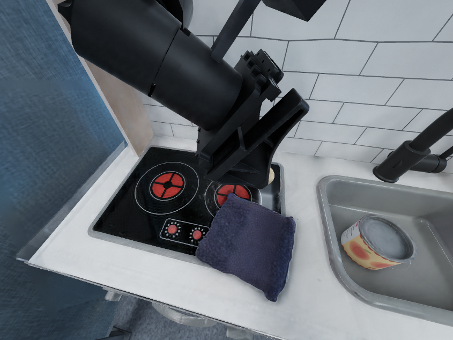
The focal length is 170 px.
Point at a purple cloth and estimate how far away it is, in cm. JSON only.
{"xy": [247, 236], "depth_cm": 21.8}
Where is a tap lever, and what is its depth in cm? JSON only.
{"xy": [442, 159], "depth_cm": 24.4}
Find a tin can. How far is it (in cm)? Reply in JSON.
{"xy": [357, 248], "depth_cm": 24.5}
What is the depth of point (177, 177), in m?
0.29
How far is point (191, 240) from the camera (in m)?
0.22
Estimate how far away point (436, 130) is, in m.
0.21
